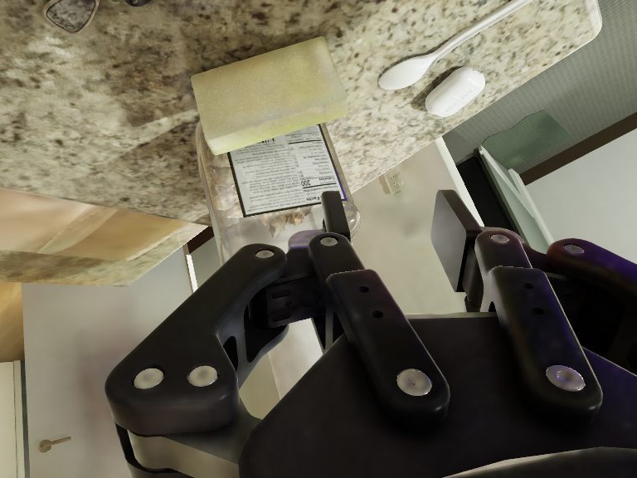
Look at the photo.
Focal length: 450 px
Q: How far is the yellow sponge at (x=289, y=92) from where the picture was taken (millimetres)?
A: 352 millimetres
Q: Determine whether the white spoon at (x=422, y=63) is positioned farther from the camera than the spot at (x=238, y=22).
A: Yes
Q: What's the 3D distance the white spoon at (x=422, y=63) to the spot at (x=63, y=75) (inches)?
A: 12.0 inches
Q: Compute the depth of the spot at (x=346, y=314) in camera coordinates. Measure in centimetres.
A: 9.3 centimetres
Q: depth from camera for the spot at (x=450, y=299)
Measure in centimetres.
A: 174.9 centimetres
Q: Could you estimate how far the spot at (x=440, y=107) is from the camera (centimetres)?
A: 47.9 centimetres
